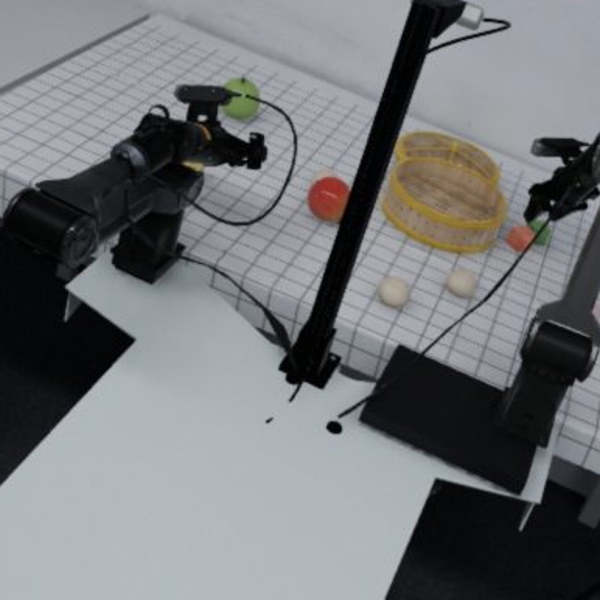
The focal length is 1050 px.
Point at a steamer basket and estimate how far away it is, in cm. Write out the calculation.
Pixel: (432, 185)
Edge pixels: (387, 185), (500, 225)
Span in pixels = √((500 − 387)² + (225 − 185)²) = 120 px
Physical span ≈ 21.3 cm
Depth = focal length × physical span / span in pixels = 1050 × 21.3 / 120 = 186.4 cm
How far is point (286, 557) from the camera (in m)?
1.192
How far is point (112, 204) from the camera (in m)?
1.382
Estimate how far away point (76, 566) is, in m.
1.107
